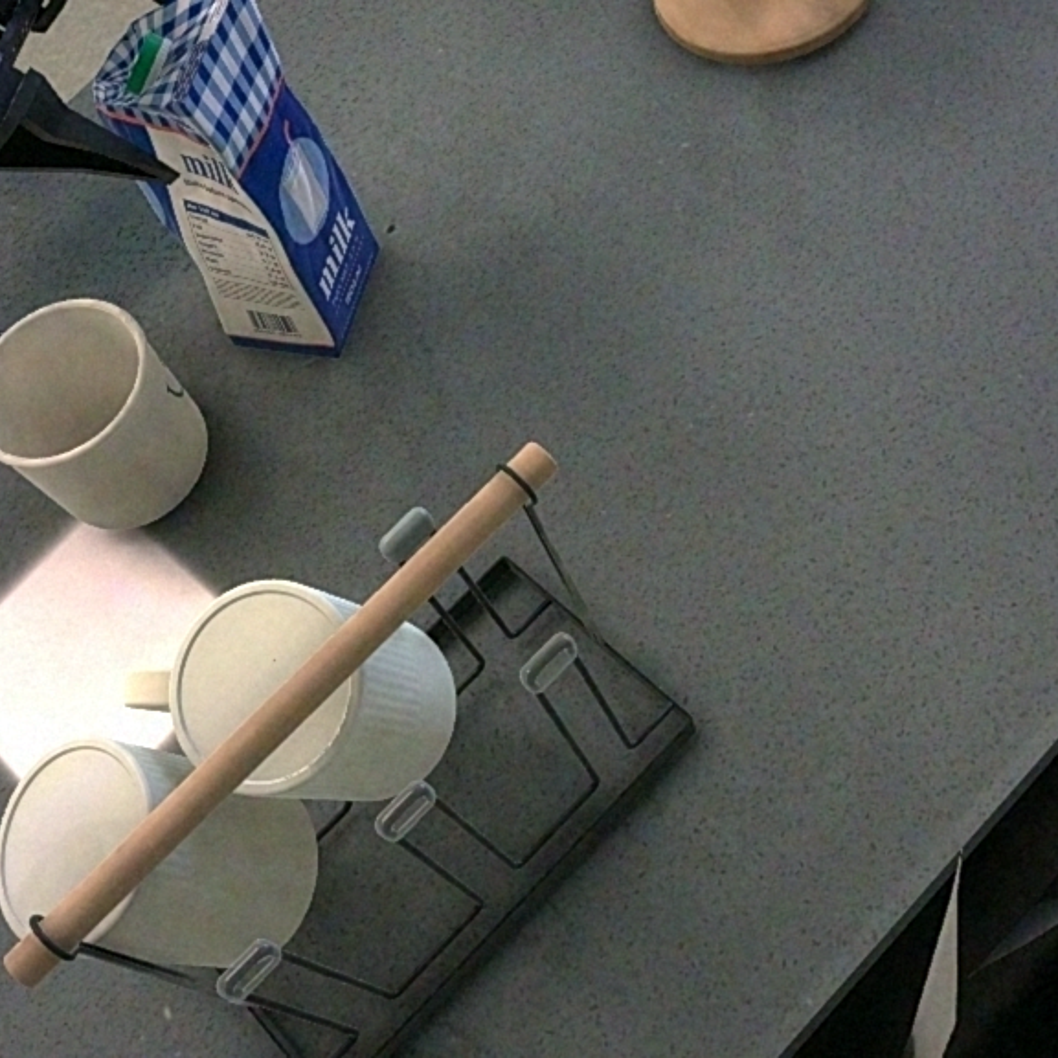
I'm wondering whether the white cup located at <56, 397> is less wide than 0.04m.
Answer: no
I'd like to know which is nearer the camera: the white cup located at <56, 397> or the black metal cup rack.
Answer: black metal cup rack
